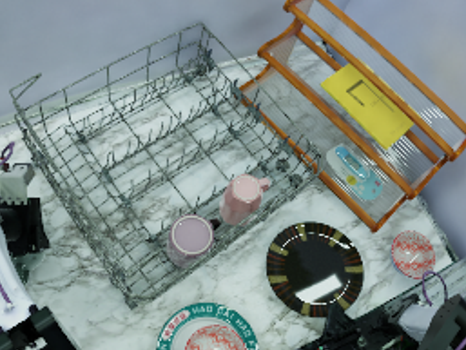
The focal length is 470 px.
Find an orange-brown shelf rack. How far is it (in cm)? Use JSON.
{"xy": [300, 62], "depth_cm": 109.3}
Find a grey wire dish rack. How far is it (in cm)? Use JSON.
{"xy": [310, 147], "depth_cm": 99.8}
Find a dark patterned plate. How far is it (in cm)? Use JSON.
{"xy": [320, 272], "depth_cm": 100.8}
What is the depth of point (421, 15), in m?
1.04
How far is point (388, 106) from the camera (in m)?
1.08
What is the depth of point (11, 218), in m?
0.71
